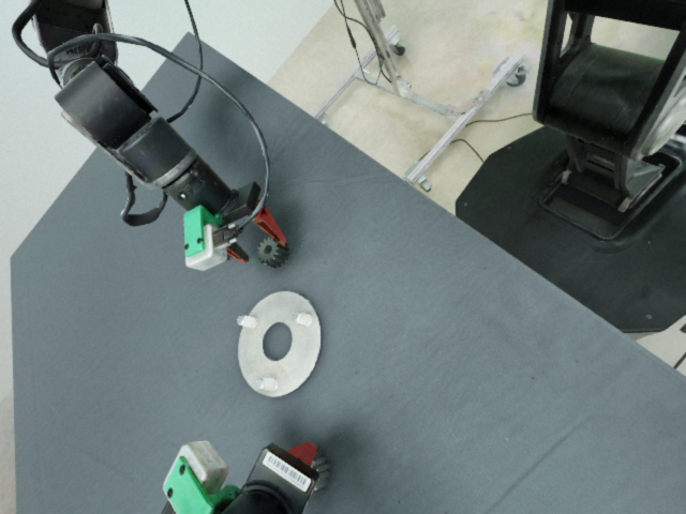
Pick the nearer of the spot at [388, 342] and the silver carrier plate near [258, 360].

spot at [388, 342]

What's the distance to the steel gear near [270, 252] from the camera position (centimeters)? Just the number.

47.5

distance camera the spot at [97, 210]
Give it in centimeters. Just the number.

84.9

